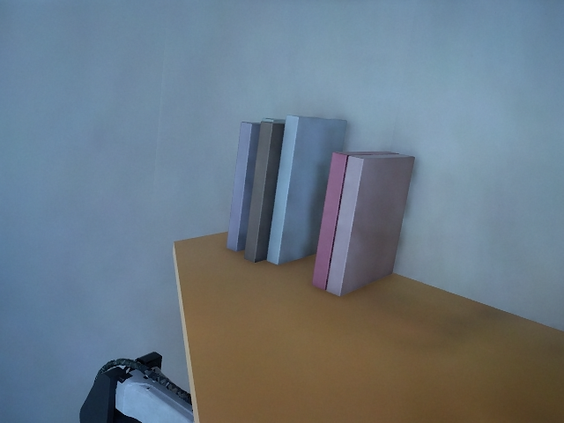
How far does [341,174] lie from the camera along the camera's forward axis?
0.722 meters

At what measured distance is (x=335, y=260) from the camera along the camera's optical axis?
74.1cm

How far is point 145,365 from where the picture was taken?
73.9 centimetres

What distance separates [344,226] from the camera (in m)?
0.727

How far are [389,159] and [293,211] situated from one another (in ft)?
0.584

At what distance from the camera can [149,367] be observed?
2.414ft

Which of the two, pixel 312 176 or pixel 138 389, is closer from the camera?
pixel 138 389

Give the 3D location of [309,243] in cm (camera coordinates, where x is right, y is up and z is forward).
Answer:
(4.8, -5.6, 90.1)

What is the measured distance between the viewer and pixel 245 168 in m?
0.846

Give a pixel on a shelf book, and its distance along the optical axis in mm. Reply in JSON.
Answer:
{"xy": [367, 180], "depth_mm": 722}

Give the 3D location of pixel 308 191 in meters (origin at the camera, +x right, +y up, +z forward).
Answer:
(0.045, 0.033, 0.858)

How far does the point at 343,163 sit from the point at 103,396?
458mm

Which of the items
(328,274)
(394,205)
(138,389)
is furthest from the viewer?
(394,205)

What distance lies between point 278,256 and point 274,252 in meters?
0.011

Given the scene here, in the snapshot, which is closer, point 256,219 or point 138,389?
point 138,389

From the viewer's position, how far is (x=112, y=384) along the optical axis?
2.288 ft

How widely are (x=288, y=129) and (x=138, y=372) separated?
417 millimetres

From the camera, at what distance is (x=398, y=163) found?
0.787m
